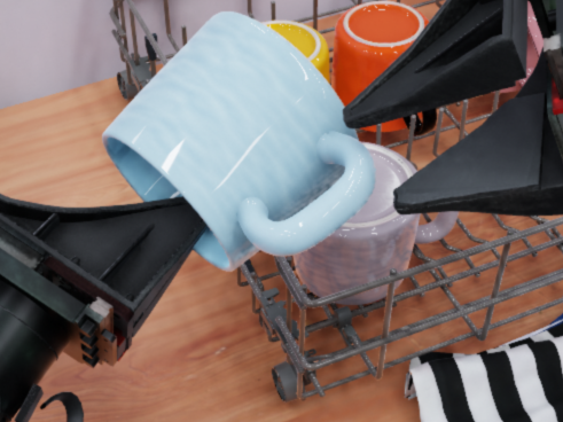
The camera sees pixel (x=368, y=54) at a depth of 88.8cm.
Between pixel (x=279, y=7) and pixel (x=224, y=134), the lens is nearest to pixel (x=224, y=134).
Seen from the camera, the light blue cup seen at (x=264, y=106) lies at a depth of 47.1cm.
